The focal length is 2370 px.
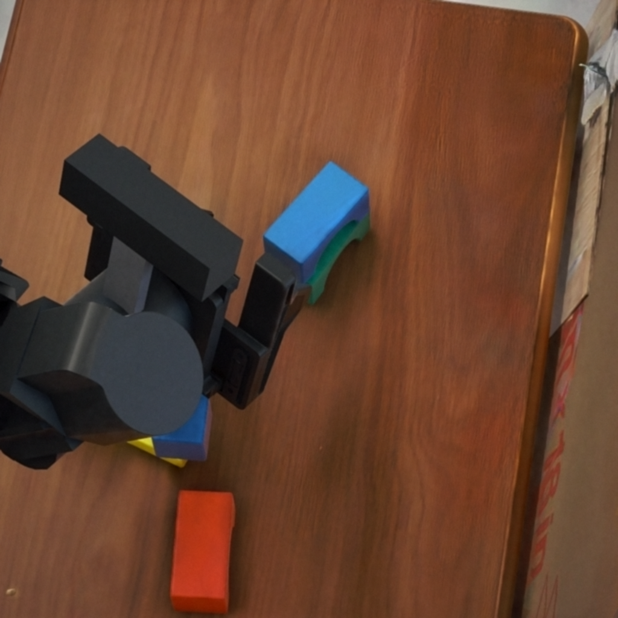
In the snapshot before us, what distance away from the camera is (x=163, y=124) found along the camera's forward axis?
1.41 meters

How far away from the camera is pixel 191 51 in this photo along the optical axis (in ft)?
4.68

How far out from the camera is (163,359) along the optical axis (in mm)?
1083

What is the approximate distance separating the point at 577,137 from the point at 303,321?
21.7cm

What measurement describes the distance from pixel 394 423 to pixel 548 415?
0.09m

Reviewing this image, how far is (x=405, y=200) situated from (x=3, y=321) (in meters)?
0.34

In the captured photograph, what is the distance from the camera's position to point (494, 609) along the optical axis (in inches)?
50.57

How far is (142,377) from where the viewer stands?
1.07m

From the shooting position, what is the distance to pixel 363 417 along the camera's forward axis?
133.1 centimetres

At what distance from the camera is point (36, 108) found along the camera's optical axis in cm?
141.5

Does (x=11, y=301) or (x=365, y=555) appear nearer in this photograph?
(x=11, y=301)

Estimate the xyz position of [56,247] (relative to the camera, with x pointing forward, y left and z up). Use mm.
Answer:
(1379, 147, 36)

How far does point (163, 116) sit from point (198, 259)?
33.2cm

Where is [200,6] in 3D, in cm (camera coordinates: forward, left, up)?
(144.0, 6.6, 18.4)

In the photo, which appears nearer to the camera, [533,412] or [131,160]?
[131,160]

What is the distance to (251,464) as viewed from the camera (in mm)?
1322

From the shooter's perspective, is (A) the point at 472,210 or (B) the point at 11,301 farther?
(A) the point at 472,210

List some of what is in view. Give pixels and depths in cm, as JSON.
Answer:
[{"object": "red block", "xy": [195, 579], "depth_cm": 126.5}, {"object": "blue arch block", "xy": [293, 238], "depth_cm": 131.0}, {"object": "crumpled wrapper", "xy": [595, 79], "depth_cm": 139.6}]
